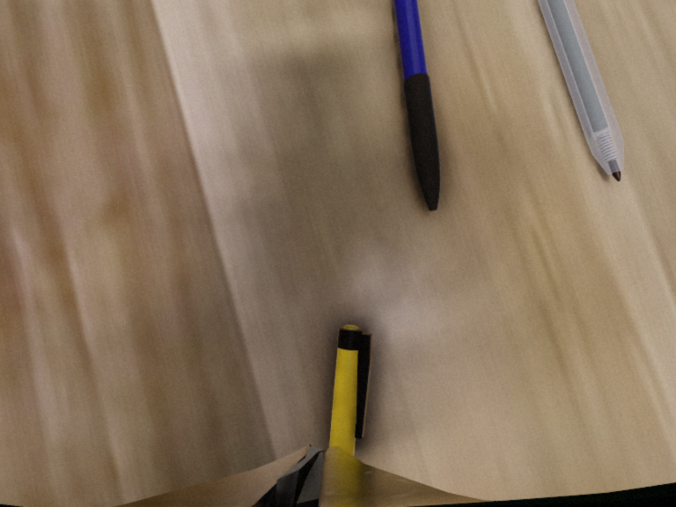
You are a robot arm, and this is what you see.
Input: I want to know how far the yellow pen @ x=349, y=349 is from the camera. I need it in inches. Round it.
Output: 4
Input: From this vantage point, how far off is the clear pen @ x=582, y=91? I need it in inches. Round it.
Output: 5
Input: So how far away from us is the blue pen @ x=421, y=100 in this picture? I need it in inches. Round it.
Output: 5
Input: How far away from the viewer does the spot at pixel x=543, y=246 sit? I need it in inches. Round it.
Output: 5
